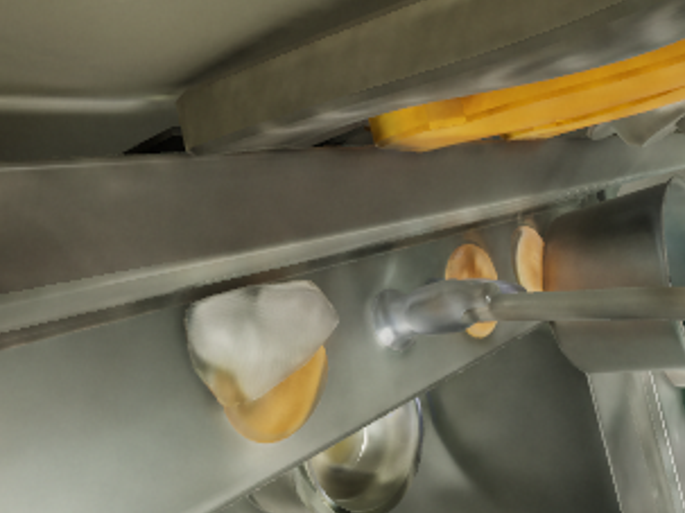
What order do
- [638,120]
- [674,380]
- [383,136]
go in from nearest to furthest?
[383,136] < [638,120] < [674,380]

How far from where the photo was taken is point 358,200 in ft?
0.647

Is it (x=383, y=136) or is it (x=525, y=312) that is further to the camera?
(x=525, y=312)

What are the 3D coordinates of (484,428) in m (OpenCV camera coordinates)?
(0.153, 0.183, 0.696)

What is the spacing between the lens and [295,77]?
12.1 cm

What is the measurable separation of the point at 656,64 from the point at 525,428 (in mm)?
580

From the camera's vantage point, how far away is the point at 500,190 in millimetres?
263

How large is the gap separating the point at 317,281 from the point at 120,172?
0.257 metres

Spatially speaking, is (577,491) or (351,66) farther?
(577,491)

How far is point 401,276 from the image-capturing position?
44.1cm

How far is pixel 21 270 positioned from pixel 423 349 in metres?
0.333

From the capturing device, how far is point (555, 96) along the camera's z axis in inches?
5.96

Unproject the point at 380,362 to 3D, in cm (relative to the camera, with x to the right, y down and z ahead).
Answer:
(2.6, 6.5, 41.4)

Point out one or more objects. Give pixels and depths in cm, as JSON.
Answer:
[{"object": "grey scrubber", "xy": [258, 333], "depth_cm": 32.0}, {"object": "chrome tap", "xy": [403, 315], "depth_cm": 40.7}]

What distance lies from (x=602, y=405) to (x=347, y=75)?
58.7cm

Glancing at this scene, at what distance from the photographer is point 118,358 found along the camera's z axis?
0.306 metres

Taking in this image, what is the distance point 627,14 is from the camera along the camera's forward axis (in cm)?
8.0

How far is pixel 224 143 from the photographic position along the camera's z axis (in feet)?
0.450
